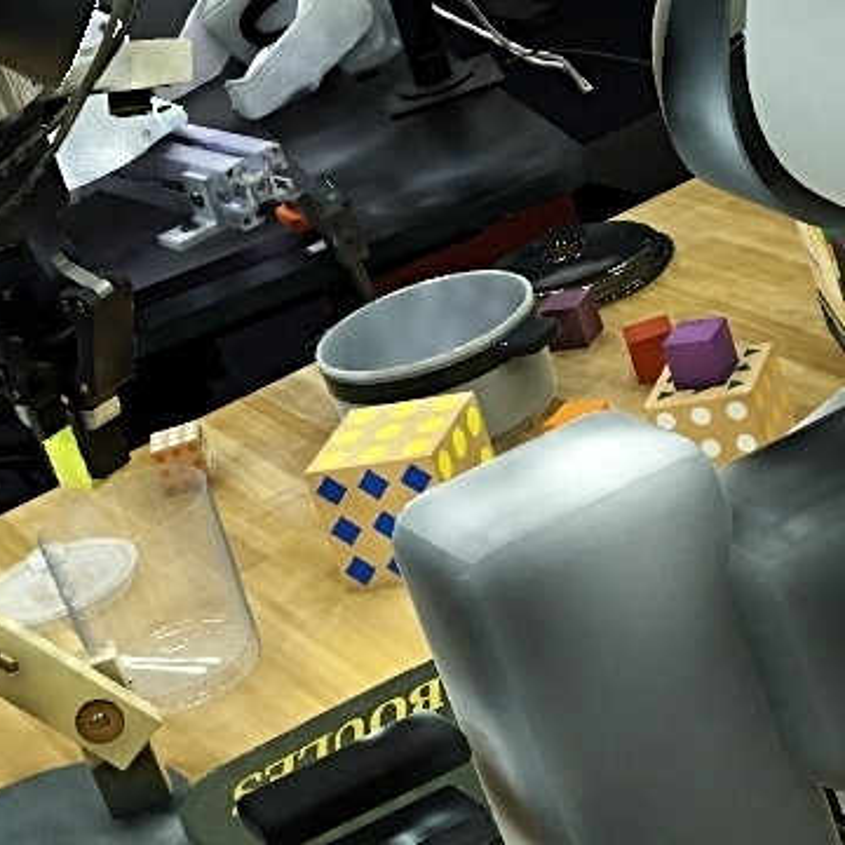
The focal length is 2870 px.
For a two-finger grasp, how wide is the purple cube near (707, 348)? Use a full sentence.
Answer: To fit around the purple cube near (707, 348), the fingers should spread 0.03 meters.
